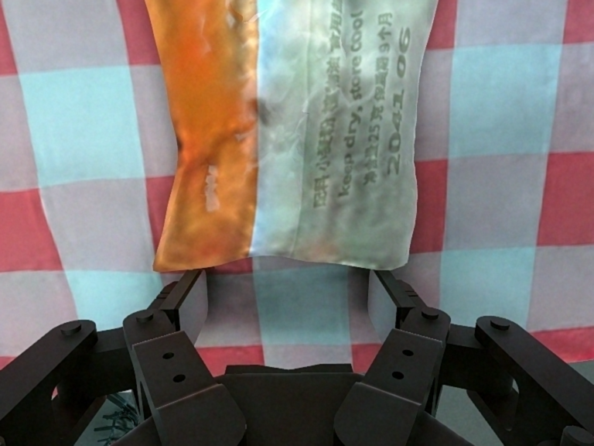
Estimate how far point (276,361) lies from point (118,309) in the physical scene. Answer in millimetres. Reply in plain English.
Somewhere around 74 mm.

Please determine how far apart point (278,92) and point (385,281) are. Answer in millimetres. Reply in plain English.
That's roughly 79 mm.

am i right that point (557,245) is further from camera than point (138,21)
Yes

